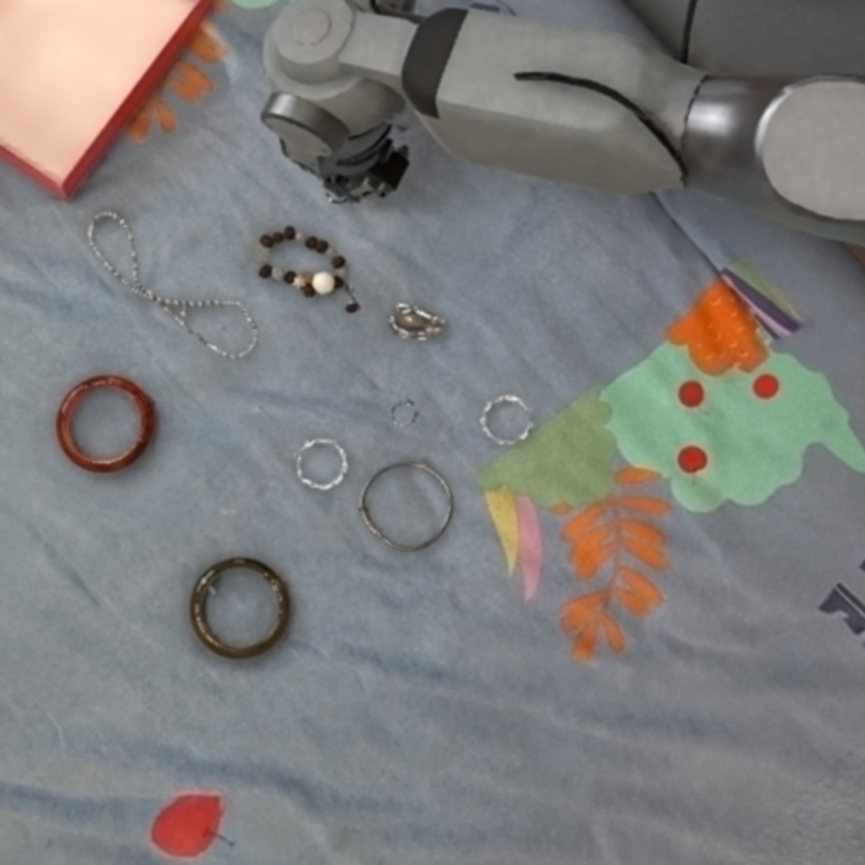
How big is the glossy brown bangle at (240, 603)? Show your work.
Actual size ≈ 7.6 cm
Endpoints: (240, 558), (240, 658)
Apparent size = 658 − 558 = 100 px
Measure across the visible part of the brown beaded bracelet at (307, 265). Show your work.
Actual size ≈ 4.3 cm
Endpoints: (299, 287), (318, 240)
Apparent size = √((318 − 299)² + (287 − 240)²) = 51 px
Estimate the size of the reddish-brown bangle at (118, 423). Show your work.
Actual size ≈ 7.7 cm
Endpoints: (56, 423), (154, 423)
Apparent size = 154 − 56 = 98 px
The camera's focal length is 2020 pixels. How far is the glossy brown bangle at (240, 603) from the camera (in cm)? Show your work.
Depth = focal length × actual size / apparent size = 2020 × 7.6 / 100 = 153.5 cm
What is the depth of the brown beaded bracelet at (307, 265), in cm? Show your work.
Depth = focal length × actual size / apparent size = 2020 × 4.3 / 51 = 170.3 cm
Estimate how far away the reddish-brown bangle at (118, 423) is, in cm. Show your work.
Depth = focal length × actual size / apparent size = 2020 × 7.7 / 98 = 158.7 cm
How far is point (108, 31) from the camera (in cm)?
169.0
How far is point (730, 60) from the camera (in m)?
1.949
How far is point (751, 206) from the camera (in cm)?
115.4
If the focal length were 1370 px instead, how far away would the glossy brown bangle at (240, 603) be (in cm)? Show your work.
Depth = focal length × actual size / apparent size = 1370 × 7.6 / 100 = 104.1 cm
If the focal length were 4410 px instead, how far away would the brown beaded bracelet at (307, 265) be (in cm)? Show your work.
Depth = focal length × actual size / apparent size = 4410 × 4.3 / 51 = 371.8 cm
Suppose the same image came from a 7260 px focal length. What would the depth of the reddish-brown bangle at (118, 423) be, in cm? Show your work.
Depth = focal length × actual size / apparent size = 7260 × 7.7 / 98 = 570.4 cm
